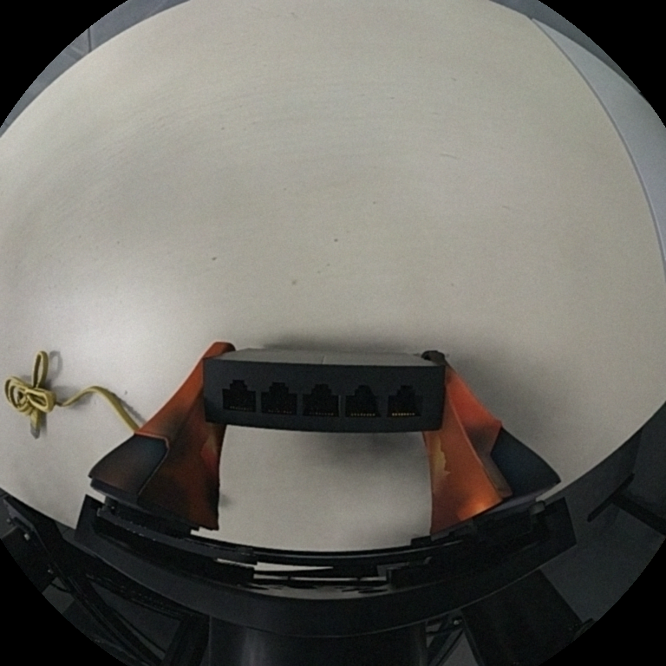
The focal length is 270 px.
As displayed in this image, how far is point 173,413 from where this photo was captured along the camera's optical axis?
75 millimetres

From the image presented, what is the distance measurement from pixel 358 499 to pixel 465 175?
0.721 feet

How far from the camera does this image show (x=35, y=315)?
13.6 cm

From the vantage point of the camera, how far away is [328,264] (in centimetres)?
14.2

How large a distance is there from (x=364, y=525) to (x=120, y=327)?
208mm

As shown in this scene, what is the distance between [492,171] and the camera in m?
0.142

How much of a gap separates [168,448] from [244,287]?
3.85 inches

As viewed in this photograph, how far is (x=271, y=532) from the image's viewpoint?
5.71 inches

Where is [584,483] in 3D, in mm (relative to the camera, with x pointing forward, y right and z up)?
(950, 1544, -926)

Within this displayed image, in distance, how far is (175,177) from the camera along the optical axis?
0.138m

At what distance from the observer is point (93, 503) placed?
0.051 metres

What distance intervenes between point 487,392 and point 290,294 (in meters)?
0.132

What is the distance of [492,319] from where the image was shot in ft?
0.474

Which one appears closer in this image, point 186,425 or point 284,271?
point 186,425

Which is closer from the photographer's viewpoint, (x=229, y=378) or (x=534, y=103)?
(x=229, y=378)

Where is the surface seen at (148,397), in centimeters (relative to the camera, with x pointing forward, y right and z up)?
(14.1, -11.8, -4.1)

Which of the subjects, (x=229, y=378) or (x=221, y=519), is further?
(x=221, y=519)

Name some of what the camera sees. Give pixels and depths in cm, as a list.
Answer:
- black network box [360, 389]: 9.8 cm
- yellow cord [36, 384]: 13.0 cm
